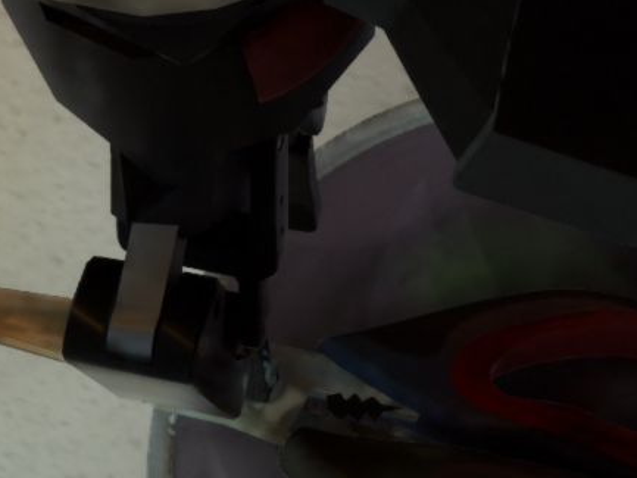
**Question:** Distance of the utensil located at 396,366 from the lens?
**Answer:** 646 mm

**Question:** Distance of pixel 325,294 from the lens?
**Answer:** 684 mm

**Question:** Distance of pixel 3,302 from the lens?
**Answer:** 641 mm

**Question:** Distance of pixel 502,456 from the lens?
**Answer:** 640 mm

